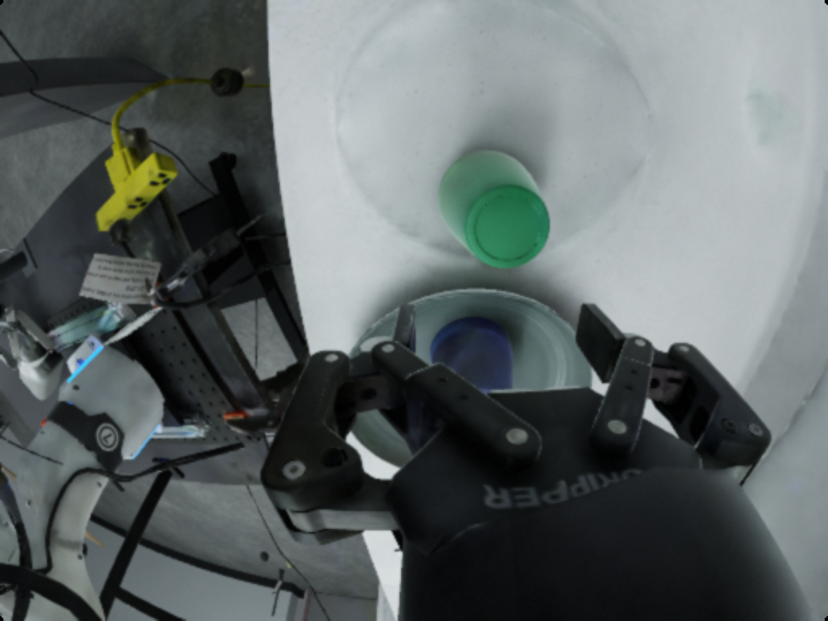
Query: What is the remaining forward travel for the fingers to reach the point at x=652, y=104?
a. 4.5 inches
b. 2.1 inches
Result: a
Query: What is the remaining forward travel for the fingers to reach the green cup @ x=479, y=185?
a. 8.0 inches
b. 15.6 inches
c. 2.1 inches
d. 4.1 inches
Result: c
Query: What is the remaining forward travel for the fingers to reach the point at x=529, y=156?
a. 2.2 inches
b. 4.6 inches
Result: b
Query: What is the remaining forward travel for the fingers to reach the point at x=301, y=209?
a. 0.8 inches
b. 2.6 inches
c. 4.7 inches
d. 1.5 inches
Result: c
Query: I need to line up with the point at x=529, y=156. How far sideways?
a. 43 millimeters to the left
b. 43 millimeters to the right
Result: b
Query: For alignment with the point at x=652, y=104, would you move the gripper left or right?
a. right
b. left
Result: a
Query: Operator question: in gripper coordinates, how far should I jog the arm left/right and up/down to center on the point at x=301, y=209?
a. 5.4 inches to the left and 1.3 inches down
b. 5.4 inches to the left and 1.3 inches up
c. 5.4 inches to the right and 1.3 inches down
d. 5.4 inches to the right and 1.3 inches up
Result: b
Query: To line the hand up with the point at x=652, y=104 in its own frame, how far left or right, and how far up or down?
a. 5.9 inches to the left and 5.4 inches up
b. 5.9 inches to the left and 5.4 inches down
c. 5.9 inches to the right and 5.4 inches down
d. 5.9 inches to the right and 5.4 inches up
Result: d
